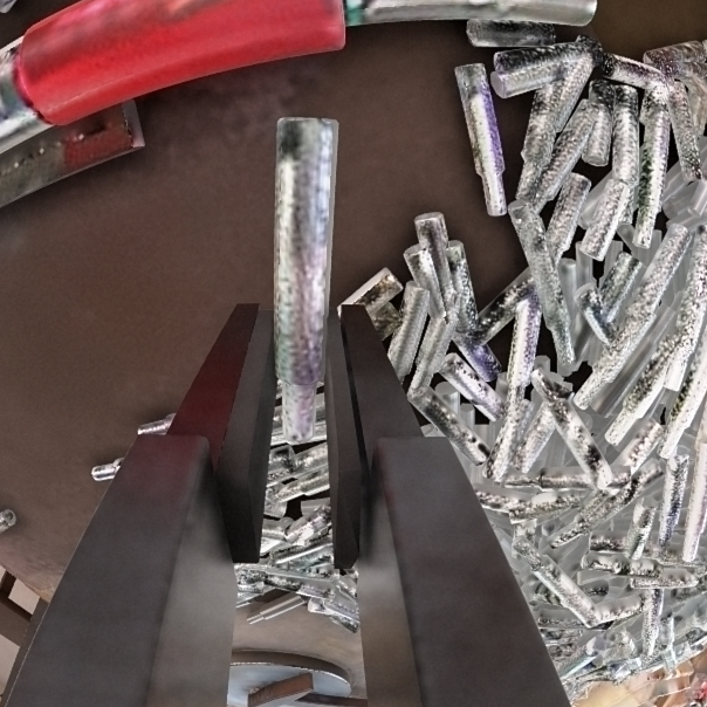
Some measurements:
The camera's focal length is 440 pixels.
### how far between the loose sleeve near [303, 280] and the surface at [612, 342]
approximately 0.111 m

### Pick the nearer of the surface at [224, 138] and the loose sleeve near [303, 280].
the loose sleeve near [303, 280]

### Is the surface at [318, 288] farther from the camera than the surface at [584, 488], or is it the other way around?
the surface at [584, 488]

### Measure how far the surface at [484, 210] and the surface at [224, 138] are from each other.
approximately 0.083 m

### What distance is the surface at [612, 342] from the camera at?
approximately 0.127 m

